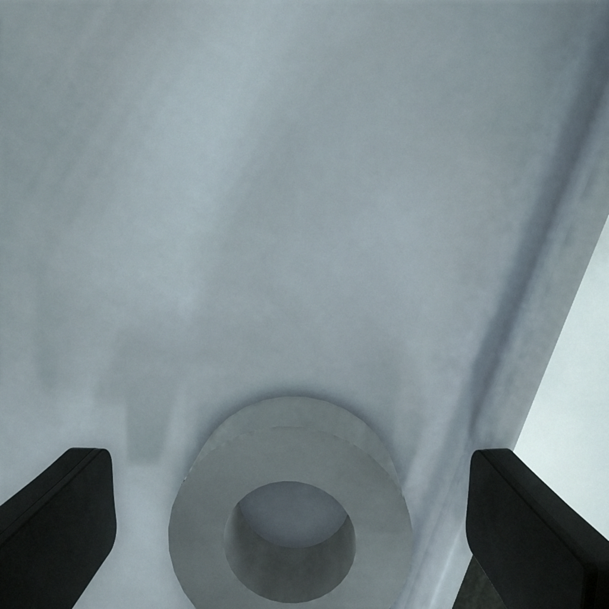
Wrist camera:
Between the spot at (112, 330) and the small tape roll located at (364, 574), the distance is 2.9 inches.
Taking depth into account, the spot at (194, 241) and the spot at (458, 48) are 2.7 inches apart.
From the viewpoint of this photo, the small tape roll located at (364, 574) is 3.6 inches away.
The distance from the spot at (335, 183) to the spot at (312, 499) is 2.9 inches.
